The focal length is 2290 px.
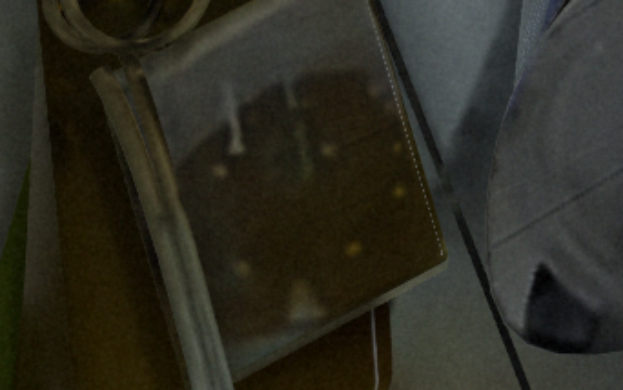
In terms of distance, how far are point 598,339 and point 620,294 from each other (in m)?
0.013

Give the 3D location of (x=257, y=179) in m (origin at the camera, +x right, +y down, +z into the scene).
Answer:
(-0.014, -0.004, 0.615)

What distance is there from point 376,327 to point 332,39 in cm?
7.9

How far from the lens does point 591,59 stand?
59.7cm

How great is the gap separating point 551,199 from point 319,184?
63 millimetres

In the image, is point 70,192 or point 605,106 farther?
point 70,192

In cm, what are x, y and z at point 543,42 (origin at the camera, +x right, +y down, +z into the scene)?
(6.0, -4.0, 59.8)

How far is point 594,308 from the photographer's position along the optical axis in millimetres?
589

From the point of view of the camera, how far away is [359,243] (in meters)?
0.610

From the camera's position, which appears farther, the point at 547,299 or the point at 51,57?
the point at 51,57

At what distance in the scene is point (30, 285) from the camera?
65.4 cm

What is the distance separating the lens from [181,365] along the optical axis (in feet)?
1.986

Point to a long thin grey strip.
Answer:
(206, 387)

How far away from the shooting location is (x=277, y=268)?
609 mm

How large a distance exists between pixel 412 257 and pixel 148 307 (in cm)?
7.6

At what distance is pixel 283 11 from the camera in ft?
2.050

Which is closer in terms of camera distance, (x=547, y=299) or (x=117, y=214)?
(x=547, y=299)

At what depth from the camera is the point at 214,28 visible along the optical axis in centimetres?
62.6
